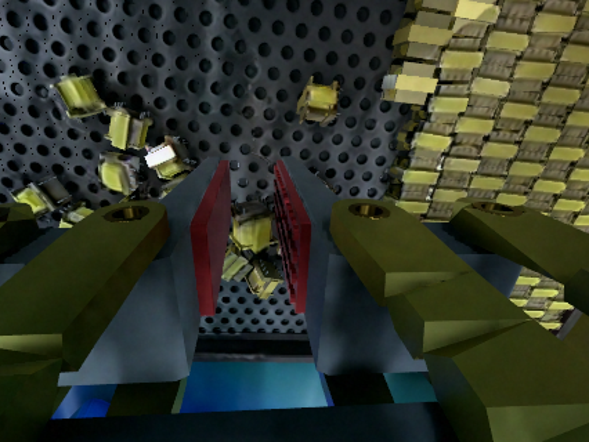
Query: Say the move that gets the fingers lined up with the yellow component at 441,198.
Result: 0.095 metres to the right / 0.016 metres down
Query: What is the depth value of the yellow component at 441,198?
Result: 0.141 metres
Query: How far must I translate sideways so my jaws align with the loose component at 38,192?
Result: 0.096 metres to the left
Query: How far should I advance the hand so its fingertips are level with the loose component at 38,192?
Result: 0.025 metres
